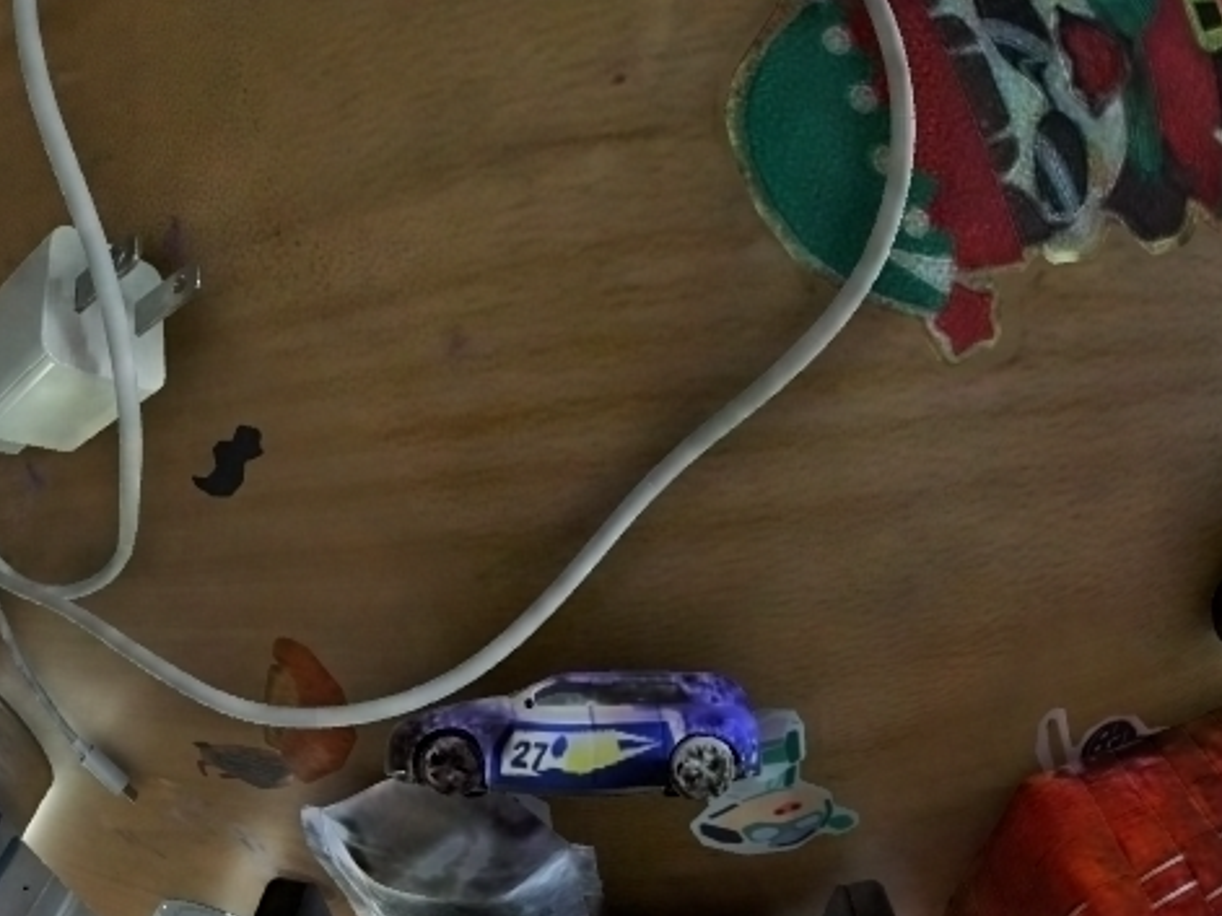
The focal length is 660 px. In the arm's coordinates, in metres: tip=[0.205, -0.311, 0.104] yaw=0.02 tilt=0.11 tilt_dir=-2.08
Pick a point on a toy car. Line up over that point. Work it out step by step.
Toy car: at (613, 727)
Spot straight below the gripper: (579, 794)
Gap right in the image ≈ 0.005 m
Gap up in the image ≈ 0.019 m
Image right, in the arm's axes = (cos(yaw), sin(yaw)) = (cos(0.02), sin(0.02)) = (1.000, 0.020)
Image up, in the arm's axes = (-sin(yaw), cos(yaw)) = (-0.020, 1.000)
Move = gap right · image right + gap up · image up = 0.005 · (1.000, 0.020) + 0.019 · (-0.020, 1.000) = (0.005, 0.019) m
Target = tip + move = (0.205, -0.311) + (0.005, 0.019) = (0.210, -0.292) m
Distance to move = √(0.005² + 0.019²) = 0.01965 m
Lined up to begin with (within 0.02 m)? 0.01965 < 0.02, so yes
